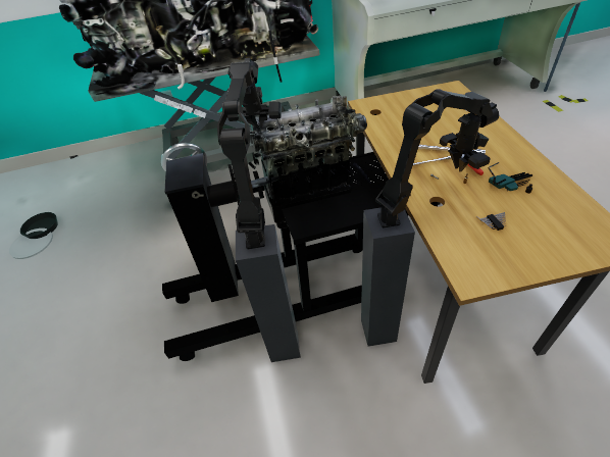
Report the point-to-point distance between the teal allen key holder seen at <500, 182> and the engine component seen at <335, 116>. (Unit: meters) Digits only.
0.65
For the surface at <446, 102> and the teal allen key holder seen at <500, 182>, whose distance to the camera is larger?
teal allen key holder seen at <500, 182>
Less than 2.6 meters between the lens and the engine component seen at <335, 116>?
Yes.
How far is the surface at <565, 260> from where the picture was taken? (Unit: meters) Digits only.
1.14
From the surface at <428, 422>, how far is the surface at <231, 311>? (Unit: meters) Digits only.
1.06
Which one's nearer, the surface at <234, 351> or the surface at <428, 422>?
surface at <428, 422>
